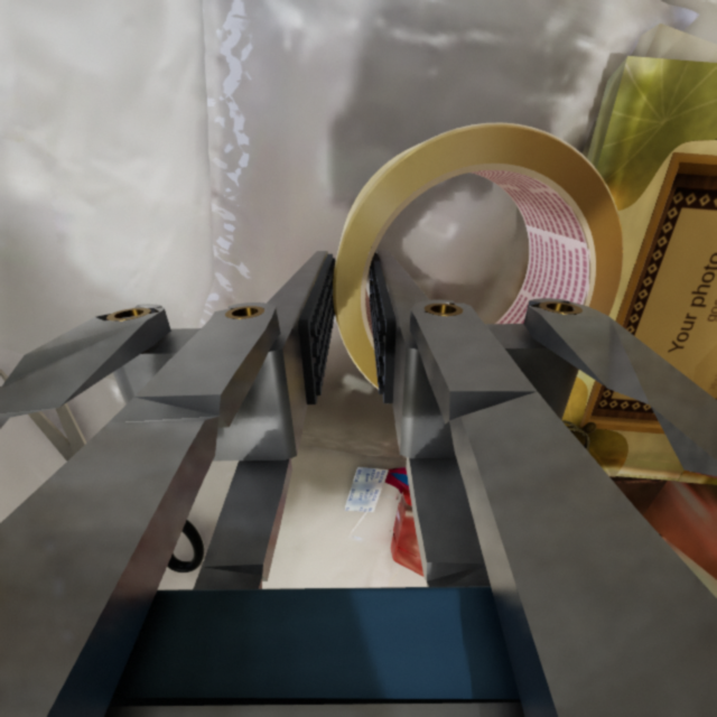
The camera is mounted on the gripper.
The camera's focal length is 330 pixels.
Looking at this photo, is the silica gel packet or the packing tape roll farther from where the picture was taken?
the silica gel packet
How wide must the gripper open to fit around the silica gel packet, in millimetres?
around 25mm
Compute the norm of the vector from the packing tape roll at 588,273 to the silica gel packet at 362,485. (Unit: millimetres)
around 215mm
